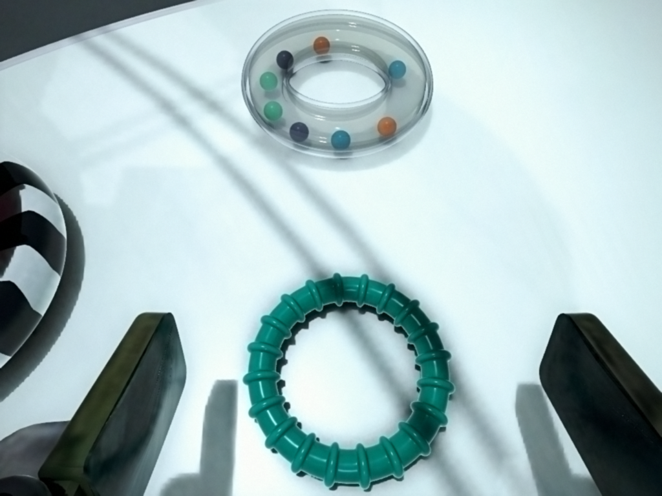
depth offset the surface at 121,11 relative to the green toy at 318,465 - 121 cm
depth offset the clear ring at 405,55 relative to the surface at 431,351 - 5 cm
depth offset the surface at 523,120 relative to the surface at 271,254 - 4 cm
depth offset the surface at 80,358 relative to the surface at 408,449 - 2 cm
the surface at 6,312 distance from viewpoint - 12 cm
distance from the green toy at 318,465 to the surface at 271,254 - 7 cm
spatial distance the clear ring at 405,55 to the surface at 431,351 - 12 cm
